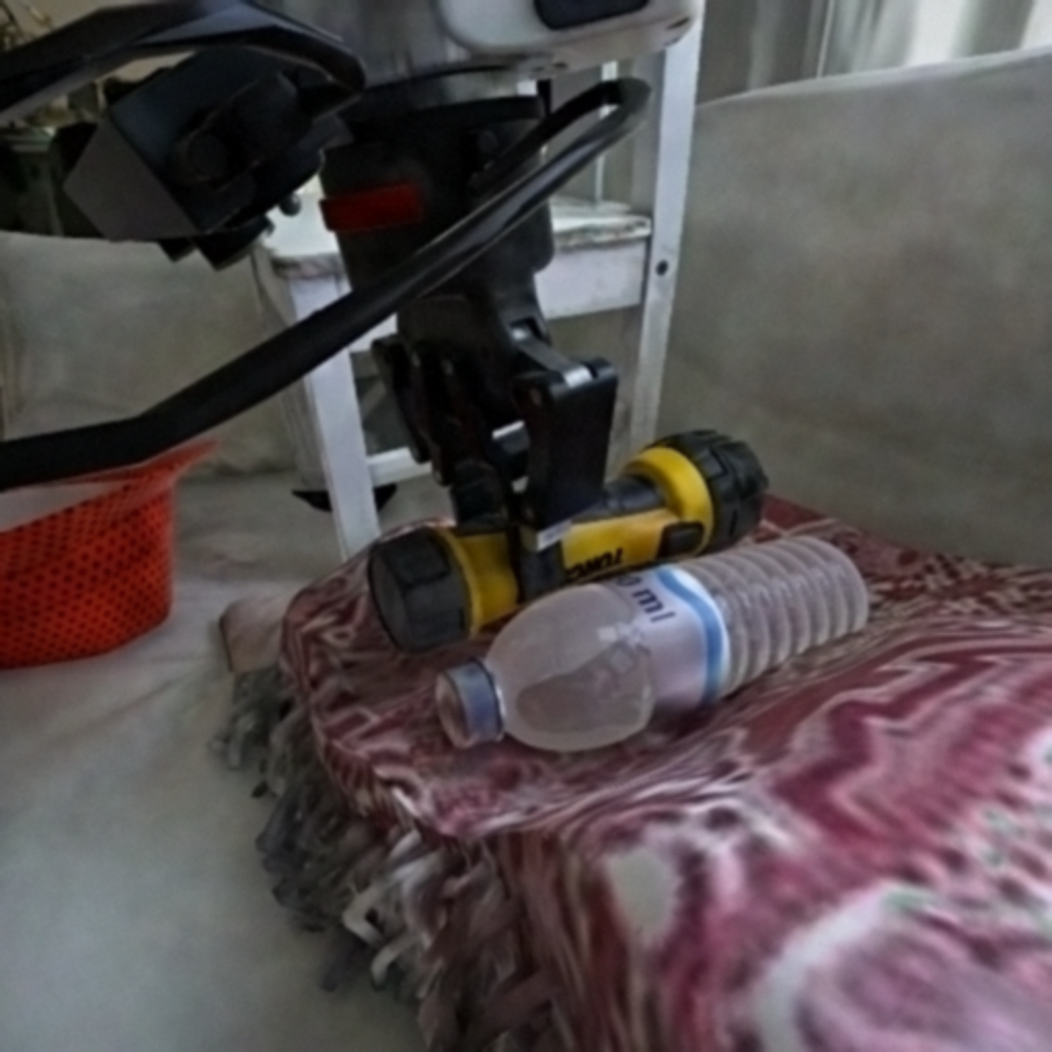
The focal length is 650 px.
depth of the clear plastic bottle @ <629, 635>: 23.1 centimeters
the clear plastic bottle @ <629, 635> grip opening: 5.7 centimeters
